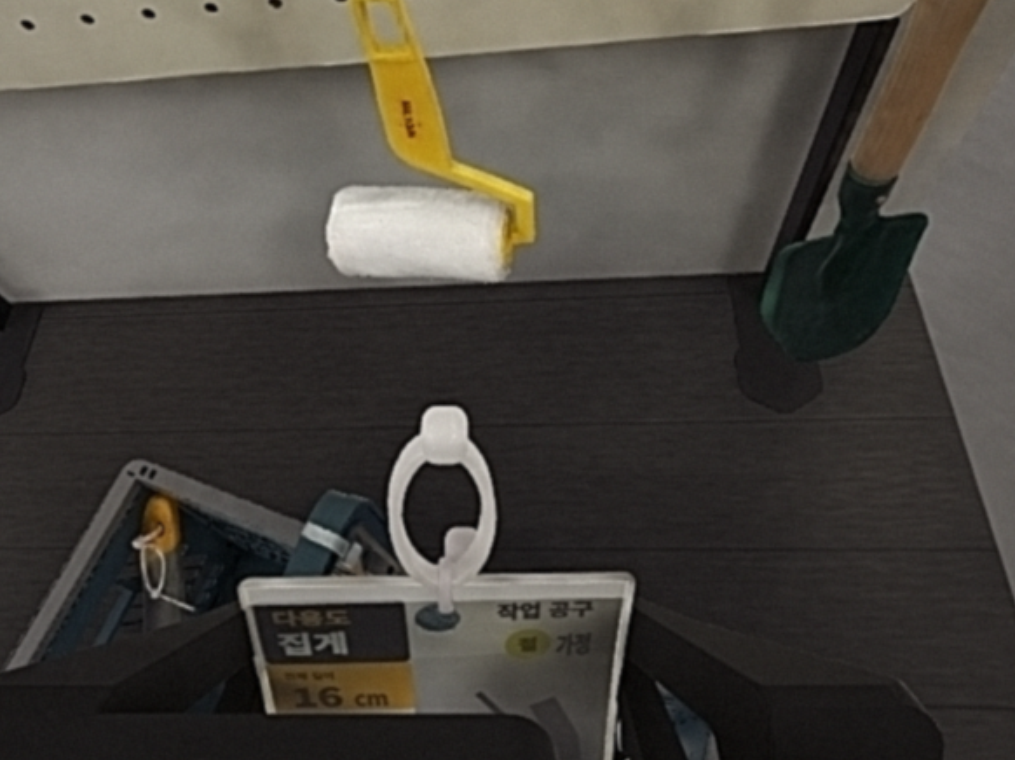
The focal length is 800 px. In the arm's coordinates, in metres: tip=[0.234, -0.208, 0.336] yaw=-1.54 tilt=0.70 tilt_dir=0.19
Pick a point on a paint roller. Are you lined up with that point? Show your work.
Paint roller: at (482, 218)
Going straight down, the gripper lands at: (524, 713)
Error right in the picture ≈ 0.004 m
Error up in the picture ≈ 0.168 m
Picture right, in the arm's axes = (cos(yaw), sin(yaw)) = (cos(-1.54), sin(-1.54)) = (0.031, -1.000)
Picture up, in the arm's axes = (-sin(yaw), cos(yaw)) = (1.000, 0.031)
Move = error right × picture right + error up × picture up = 0.004 × (0.031, -1.000) + 0.168 × (1.000, 0.031) = (0.168, 0.001) m
New position = tip + move = (0.234, -0.208) + (0.168, 0.001) = (0.402, -0.207) m
Distance to move = √(0.168² + 0.001²) = 0.168 m
Lined up (within 0.02 m)? 0.168 ≥ 0.02, so no
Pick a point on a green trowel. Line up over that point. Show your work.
Green trowel: at (867, 264)
Going straight down, the gripper lands at: (524, 713)
Error right in the picture ≈ 0.164 m
Error up in the picture ≈ 0.155 m
Picture right, in the arm's axes = (cos(yaw), sin(yaw)) = (cos(-1.54), sin(-1.54)) = (0.031, -1.000)
Picture up, in the arm's axes = (-sin(yaw), cos(yaw)) = (1.000, 0.031)
Move = error right × picture right + error up × picture up = 0.164 × (0.031, -1.000) + 0.155 × (1.000, 0.031) = (0.160, -0.159) m
New position = tip + move = (0.234, -0.208) + (0.160, -0.159) = (0.394, -0.367) m
Distance to move = √(0.160² + (-0.159)²) = 0.226 m
Already lined up (within 0.02 m)? 0.226 ≥ 0.02, so no
